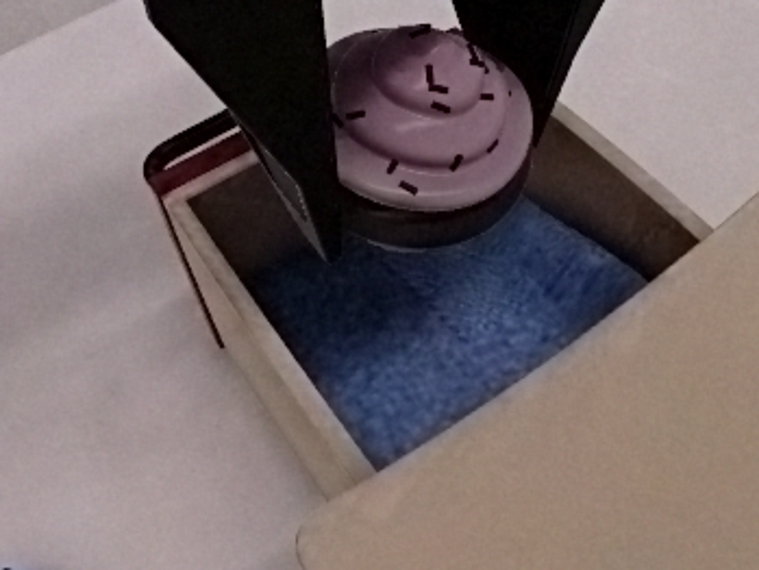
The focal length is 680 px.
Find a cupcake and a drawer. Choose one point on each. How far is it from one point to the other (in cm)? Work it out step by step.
Cupcake: at (429, 188), depth: about 12.3 cm
Drawer: at (229, 207), depth: about 19.7 cm
Difference in the image plane: about 4.4 cm
Depth difference = 19.7 - 12.3 = 7.4 cm
Straight-line distance = sqrt(difference in the image plane^2 + depth difference^2) = sqrt(4.4^2 + 7.4^2) = 8.6 cm
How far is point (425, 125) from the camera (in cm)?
12.1
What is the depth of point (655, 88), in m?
0.316
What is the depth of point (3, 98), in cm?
37.9
